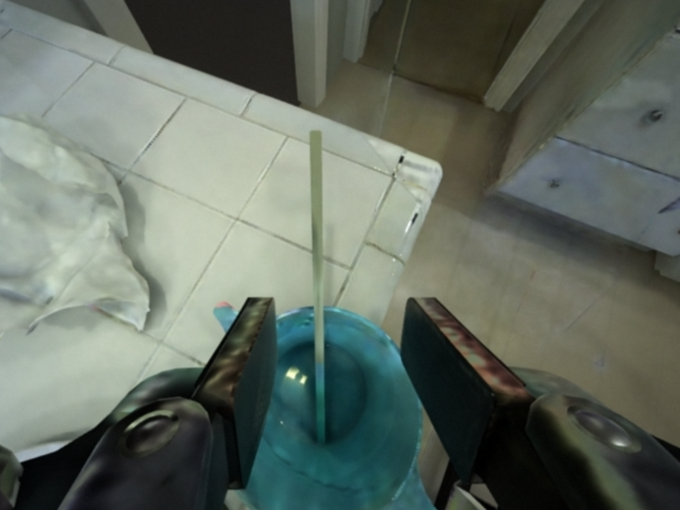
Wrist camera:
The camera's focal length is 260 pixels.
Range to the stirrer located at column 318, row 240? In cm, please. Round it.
12cm.
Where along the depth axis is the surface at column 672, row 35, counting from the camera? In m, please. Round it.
0.72m.
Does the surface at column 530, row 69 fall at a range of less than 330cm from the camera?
Yes.
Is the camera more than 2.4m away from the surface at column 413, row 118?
No.
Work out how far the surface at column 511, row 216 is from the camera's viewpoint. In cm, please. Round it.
136cm.
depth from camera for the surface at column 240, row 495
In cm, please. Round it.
10cm.
